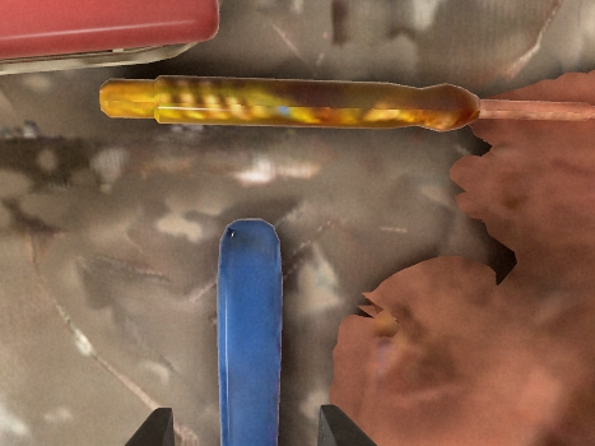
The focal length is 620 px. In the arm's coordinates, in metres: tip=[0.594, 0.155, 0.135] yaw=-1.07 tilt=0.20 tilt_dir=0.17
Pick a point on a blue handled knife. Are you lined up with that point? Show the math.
Blue handled knife: pixel (246, 377)
Going straight down, the gripper lands at: (231, 347)
Error right in the picture ≈ 0.004 m
Error up in the picture ≈ -0.008 m
Picture right, in the arm's axes = (cos(yaw), sin(yaw)) = (cos(-1.07), sin(-1.07)) = (0.480, -0.877)
Picture up, in the arm's axes = (-sin(yaw), cos(yaw)) = (0.877, 0.480)
Move = error right × picture right + error up × picture up = 0.004 × (0.480, -0.877) + (-0.008) × (0.877, 0.480) = (-0.005, -0.007) m
New position = tip + move = (0.594, 0.155) + (-0.005, -0.007) = (0.589, 0.148) m
Length of the move = √((-0.005)² + (-0.007)²) = 0.009 m
Lined up (within 0.02 m)? 0.009 < 0.02, so yes
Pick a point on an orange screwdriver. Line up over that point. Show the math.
Orange screwdriver: pixel (251, 106)
Going straight down, the gripper lands at: (231, 347)
Error right in the picture ≈ 0.005 m
Error up in the picture ≈ 0.058 m
Picture right, in the arm's axes = (cos(yaw), sin(yaw)) = (cos(-1.07), sin(-1.07)) = (0.480, -0.877)
Picture up, in the arm's axes = (-sin(yaw), cos(yaw)) = (0.877, 0.480)
Move = error right × picture right + error up × picture up = 0.005 × (0.480, -0.877) + 0.058 × (0.877, 0.480) = (0.053, 0.023) m
New position = tip + move = (0.594, 0.155) + (0.053, 0.023) = (0.647, 0.178) m
Length of the move = √(0.053² + 0.023²) = 0.058 m
Lined up already (within 0.02 m)? 0.058 ≥ 0.02, so no
